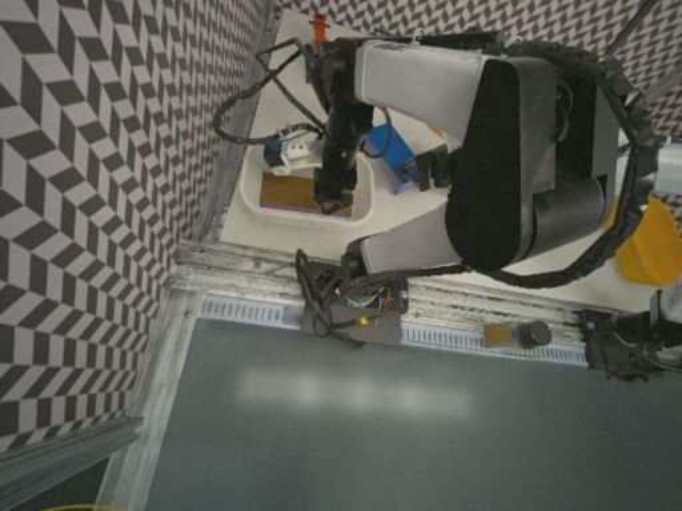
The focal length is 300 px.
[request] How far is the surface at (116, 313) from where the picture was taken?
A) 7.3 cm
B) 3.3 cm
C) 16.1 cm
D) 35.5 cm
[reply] D
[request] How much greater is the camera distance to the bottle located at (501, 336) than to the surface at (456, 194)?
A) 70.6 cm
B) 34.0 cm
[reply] B
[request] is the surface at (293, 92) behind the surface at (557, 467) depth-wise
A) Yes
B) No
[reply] A
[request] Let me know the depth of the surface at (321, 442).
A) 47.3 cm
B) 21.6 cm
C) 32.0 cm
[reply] A
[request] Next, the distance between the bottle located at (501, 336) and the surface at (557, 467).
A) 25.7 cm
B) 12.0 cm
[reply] A
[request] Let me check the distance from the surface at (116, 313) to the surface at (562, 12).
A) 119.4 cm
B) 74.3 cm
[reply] A
